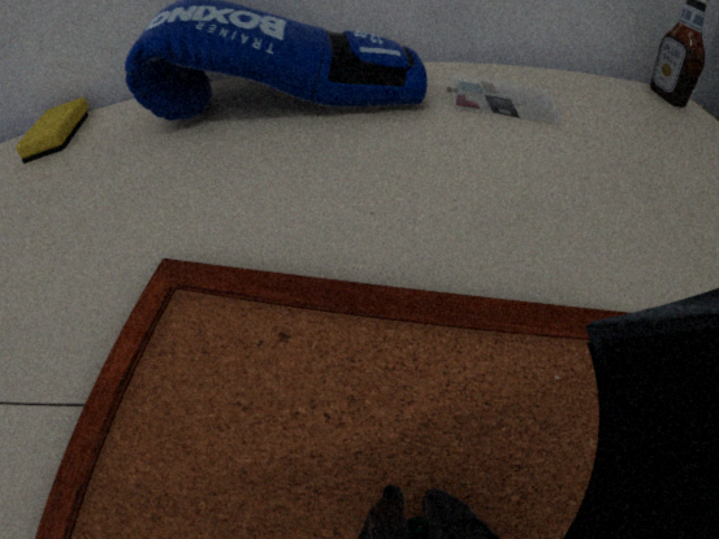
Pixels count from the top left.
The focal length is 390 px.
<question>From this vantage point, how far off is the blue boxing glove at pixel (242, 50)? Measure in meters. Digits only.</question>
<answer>0.27</answer>
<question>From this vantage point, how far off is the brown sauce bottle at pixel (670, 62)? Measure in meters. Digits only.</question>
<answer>0.39</answer>
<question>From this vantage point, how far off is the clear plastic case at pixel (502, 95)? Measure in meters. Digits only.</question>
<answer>0.36</answer>
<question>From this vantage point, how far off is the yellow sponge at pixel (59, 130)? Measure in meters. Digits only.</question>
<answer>0.33</answer>
